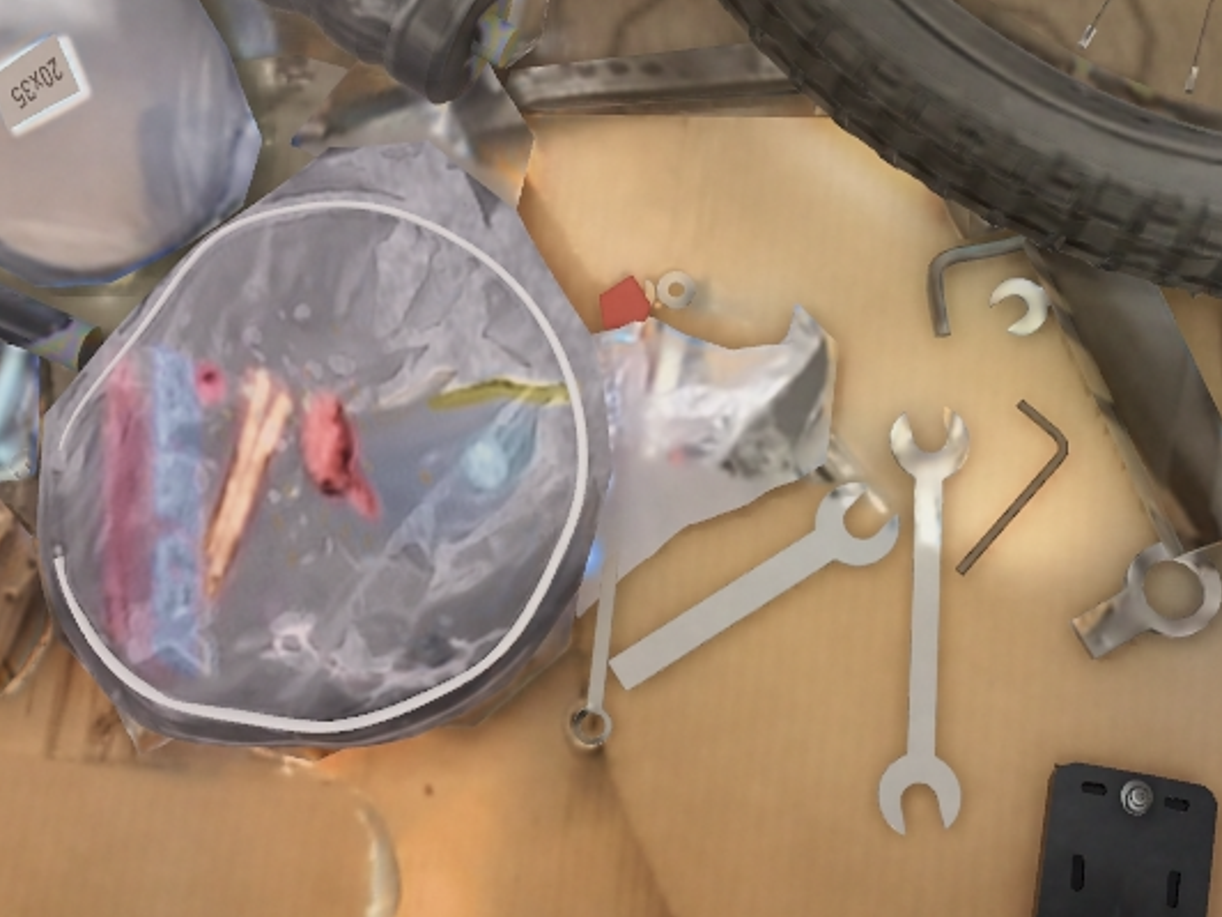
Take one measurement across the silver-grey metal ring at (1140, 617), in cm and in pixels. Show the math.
True size ≈ 3.3 cm
Edge pixels: (1123, 580), (1177, 636)
Apparent size = √((1177 - 1123)² + (636 - 580)²) = 78 px
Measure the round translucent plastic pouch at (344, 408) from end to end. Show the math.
True size ≈ 25.7 cm
Edge pixels: (39, 475), (597, 354)
Apparent size = √((597 - 39)² + (475 - 354)²) = 571 px
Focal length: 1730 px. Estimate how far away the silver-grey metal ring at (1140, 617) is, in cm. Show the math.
Distance = focal length × true size / apparent size = 1730 × 3.3 / 78 = 73.2 cm
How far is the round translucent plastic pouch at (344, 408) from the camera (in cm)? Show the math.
Distance = focal length × true size / apparent size = 1730 × 25.7 / 571 = 77.9 cm
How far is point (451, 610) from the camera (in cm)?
70.7
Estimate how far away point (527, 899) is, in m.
0.748
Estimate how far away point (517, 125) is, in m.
0.811
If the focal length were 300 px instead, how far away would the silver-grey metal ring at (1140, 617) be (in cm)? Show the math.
Distance = focal length × true size / apparent size = 300 × 3.3 / 78 = 12.7 cm
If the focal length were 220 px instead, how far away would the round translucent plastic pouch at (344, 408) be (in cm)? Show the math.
Distance = focal length × true size / apparent size = 220 × 25.7 / 571 = 9.9 cm
